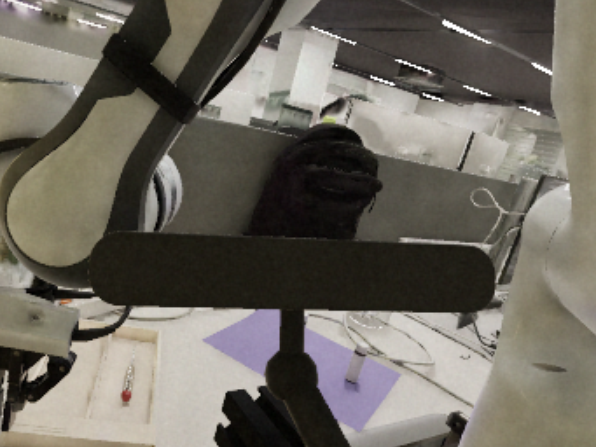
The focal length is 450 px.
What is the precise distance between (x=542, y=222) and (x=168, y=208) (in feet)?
0.986

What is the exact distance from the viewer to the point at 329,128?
4.295 ft

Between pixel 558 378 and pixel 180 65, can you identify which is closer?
pixel 180 65

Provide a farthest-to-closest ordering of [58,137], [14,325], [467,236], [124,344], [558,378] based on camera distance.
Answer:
[467,236]
[124,344]
[558,378]
[14,325]
[58,137]

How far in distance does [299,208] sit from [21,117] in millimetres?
967

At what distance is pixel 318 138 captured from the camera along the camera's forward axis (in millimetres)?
1296

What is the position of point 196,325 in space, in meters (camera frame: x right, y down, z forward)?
(-0.211, 0.208, 0.894)

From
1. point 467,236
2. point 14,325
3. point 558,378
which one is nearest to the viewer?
point 14,325

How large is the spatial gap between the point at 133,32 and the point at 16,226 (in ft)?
0.450

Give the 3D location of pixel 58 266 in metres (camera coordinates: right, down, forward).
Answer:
(-0.151, 0.027, 0.263)

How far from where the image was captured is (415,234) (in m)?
1.882

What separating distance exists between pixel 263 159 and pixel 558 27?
1.015 metres

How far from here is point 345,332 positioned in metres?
1.077

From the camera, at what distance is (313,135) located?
4.243 ft

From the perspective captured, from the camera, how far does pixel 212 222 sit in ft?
4.206

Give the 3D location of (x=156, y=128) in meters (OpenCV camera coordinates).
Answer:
(-0.086, -0.058, 0.264)

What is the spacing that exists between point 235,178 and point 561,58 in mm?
1009

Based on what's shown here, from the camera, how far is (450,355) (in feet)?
3.702

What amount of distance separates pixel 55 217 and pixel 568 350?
385mm

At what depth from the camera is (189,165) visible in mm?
1181

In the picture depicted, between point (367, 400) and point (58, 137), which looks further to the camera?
point (367, 400)

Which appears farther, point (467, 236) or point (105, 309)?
point (467, 236)

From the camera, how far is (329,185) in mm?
1257
